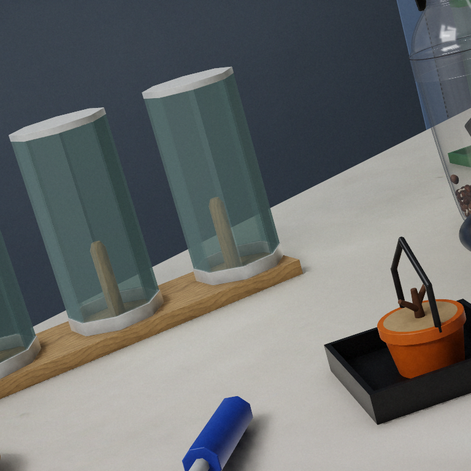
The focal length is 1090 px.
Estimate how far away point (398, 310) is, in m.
0.719
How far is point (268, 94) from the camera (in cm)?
174.5
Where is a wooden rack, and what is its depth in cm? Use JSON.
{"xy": [66, 350], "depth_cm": 91.2}
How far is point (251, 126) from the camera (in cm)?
172.7
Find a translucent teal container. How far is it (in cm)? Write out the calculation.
Pixel: (89, 265)
Edge pixels: (54, 117), (123, 329)
Size in pixels = √((123 − 54)² + (329 − 117)²) = 223 px
Physical size ≈ 18.7 cm
Depth = focal length × physical size / size in pixels = 1090 × 18.7 / 223 = 91.4 cm
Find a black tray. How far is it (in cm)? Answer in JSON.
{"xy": [362, 366], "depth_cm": 73.3}
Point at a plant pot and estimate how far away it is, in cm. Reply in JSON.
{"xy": [431, 332], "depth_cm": 67.1}
